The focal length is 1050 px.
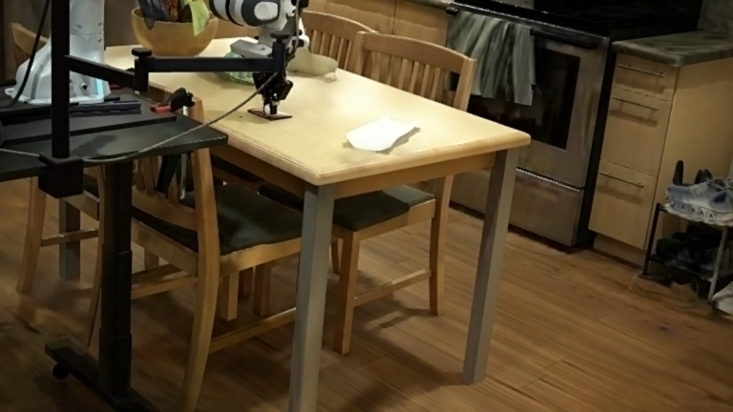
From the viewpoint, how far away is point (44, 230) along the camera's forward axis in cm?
388.0

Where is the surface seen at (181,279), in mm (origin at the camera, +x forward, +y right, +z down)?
(3170, -555, 222)

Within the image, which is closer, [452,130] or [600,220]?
[452,130]

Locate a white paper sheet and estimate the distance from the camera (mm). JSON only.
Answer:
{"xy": [374, 142], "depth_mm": 2637}

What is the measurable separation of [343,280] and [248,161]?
0.62m

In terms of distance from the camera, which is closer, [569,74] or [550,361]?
[550,361]

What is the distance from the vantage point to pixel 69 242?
11.327ft

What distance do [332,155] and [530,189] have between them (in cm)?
184.7

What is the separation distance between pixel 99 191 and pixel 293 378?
827 mm

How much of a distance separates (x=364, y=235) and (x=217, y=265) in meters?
0.56

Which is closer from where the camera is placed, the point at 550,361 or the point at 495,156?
the point at 495,156

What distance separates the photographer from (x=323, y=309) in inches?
100.57

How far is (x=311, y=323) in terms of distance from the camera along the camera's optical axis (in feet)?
8.34

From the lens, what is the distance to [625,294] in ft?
12.57

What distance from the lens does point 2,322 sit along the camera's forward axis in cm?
318.0

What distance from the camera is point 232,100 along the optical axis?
2.90 m

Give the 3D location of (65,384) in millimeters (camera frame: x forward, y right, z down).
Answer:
(2880, -823, 489)

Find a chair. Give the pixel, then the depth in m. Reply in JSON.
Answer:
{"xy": [240, 240], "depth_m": 2.798}

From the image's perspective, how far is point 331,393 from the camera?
9.748 ft
